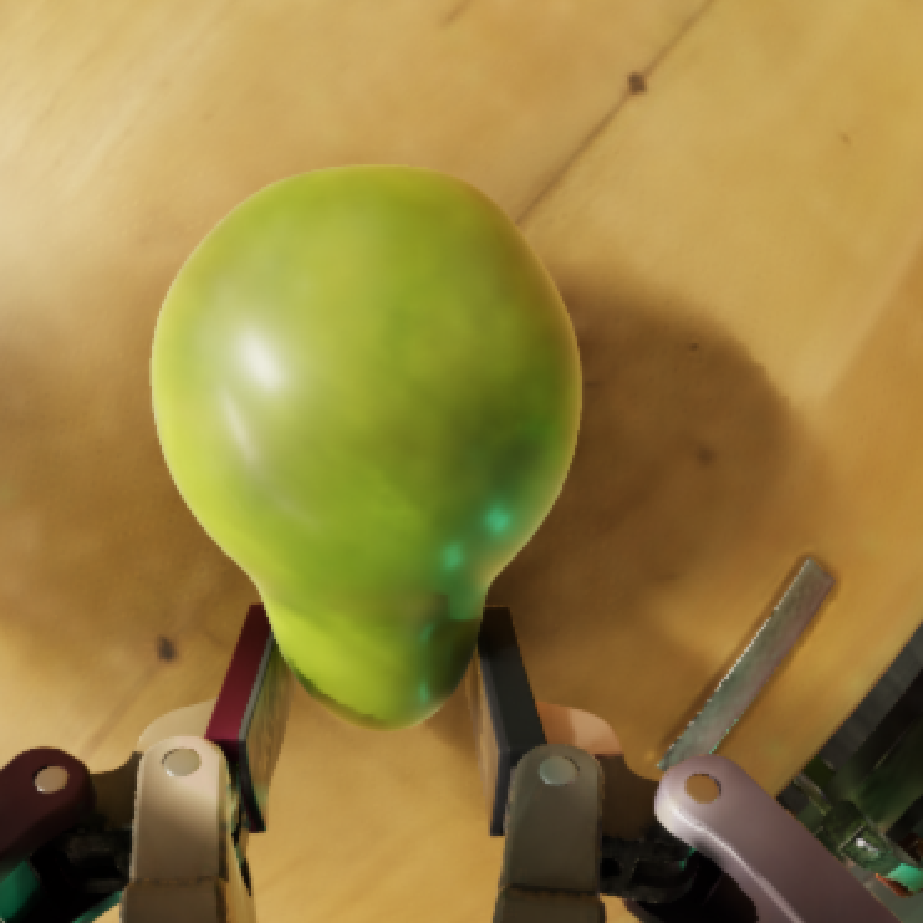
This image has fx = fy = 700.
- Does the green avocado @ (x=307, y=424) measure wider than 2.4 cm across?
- yes
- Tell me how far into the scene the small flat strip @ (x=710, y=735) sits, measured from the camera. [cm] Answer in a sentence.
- The small flat strip @ (x=710, y=735) has a depth from the camera of 13.9 cm.
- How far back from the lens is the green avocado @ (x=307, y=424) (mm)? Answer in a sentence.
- The green avocado @ (x=307, y=424) sits 75 mm from the camera.
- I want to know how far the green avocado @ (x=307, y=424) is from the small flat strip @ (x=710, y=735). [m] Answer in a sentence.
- The distance of the green avocado @ (x=307, y=424) from the small flat strip @ (x=710, y=735) is about 0.126 m.
